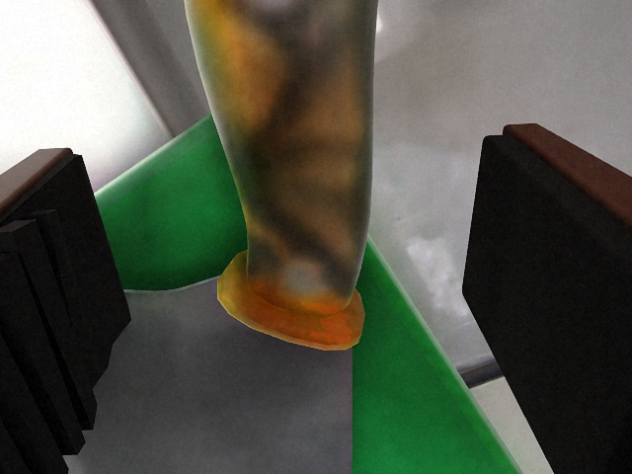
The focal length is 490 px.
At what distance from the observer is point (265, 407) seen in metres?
0.109

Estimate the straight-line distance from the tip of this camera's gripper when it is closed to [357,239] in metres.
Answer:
0.013

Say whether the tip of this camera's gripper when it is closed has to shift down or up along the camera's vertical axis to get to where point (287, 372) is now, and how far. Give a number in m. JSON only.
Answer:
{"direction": "down", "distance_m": 0.030}

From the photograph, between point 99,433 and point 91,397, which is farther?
point 99,433

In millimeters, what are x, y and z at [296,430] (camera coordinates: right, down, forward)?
(-4, 44, 112)

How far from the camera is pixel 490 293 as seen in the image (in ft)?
0.210

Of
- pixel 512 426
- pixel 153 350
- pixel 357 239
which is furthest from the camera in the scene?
pixel 512 426

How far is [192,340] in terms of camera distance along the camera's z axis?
0.330 feet

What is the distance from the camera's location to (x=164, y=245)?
3.87 inches

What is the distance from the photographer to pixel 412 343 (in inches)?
4.36

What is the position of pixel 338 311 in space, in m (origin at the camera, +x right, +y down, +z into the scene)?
(0.004, 0.013, 0.088)

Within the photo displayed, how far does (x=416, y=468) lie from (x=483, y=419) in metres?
0.022

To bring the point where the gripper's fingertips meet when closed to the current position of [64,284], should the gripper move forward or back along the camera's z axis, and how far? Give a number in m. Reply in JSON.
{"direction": "back", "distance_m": 0.017}

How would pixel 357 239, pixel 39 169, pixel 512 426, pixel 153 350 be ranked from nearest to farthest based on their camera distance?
pixel 39 169 → pixel 357 239 → pixel 153 350 → pixel 512 426

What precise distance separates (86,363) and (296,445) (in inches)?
2.71

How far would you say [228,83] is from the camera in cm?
6.6

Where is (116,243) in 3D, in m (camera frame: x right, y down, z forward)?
(-0.040, 0.001, 0.098)

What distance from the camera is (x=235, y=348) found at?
0.102m

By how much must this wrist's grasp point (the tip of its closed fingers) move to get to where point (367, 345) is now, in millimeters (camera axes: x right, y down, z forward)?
(15, 25, 41)

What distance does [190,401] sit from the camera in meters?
0.108

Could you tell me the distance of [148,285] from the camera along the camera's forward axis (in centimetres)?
10.2

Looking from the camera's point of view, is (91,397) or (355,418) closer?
(91,397)

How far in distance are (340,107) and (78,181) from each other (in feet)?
0.115

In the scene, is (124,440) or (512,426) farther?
(512,426)

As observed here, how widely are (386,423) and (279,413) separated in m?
0.028

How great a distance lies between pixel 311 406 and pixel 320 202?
5.7 centimetres
